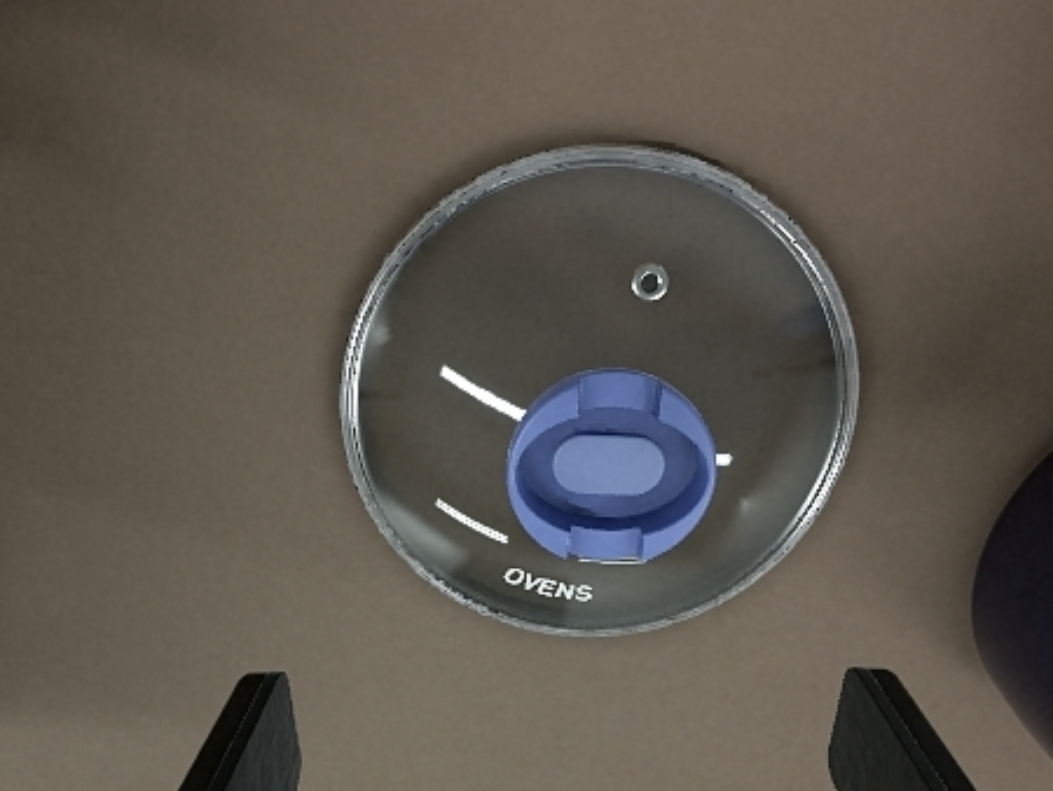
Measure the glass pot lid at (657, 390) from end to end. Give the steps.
Physical size ≈ 16.9 cm
Edges: (339, 390), (858, 390)
Apparent size = 858 − 339 = 519 px
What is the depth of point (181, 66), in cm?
20.2
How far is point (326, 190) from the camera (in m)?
0.21
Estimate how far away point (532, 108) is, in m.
0.21
